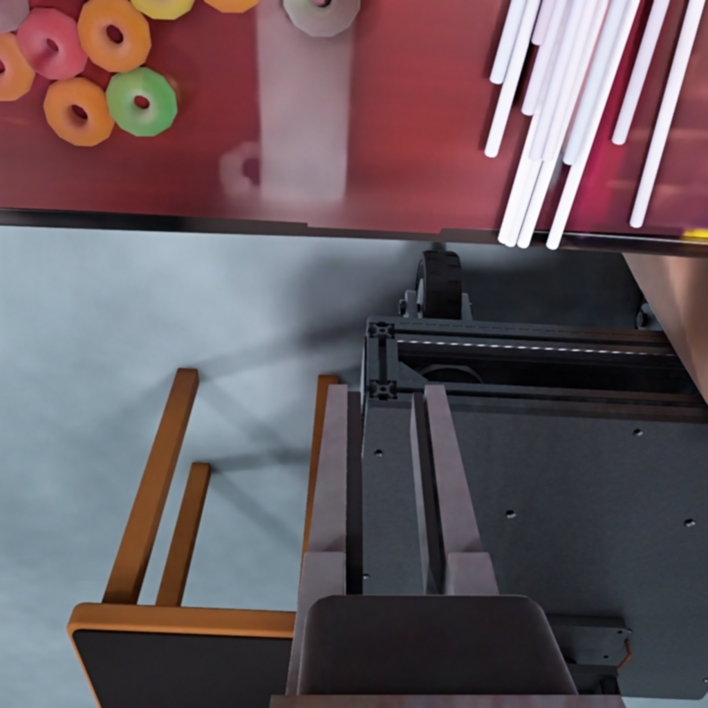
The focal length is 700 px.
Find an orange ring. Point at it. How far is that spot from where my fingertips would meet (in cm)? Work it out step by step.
Where the fingertips would meet: at (385, 409), depth ≈ 15.8 cm
Orange ring: at (98, 19), depth ≈ 16.5 cm
Ahead = object depth − fingertip depth = 16.5 − 15.8 = 0.7 cm
Right of the fingertips ≈ -6.7 cm
Down from the fingertips ≈ -9.1 cm
Straight-line distance = √(ahead² + right² + down²) = √(0.7² + (-6.7)² + (-9.1)²) = 11.3 cm
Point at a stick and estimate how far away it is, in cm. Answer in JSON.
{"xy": [662, 124], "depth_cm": 18.2}
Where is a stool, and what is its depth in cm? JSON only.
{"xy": [104, 641], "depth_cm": 75.6}
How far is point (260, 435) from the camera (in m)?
1.196
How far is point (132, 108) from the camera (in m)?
0.180
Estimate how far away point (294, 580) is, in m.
1.473
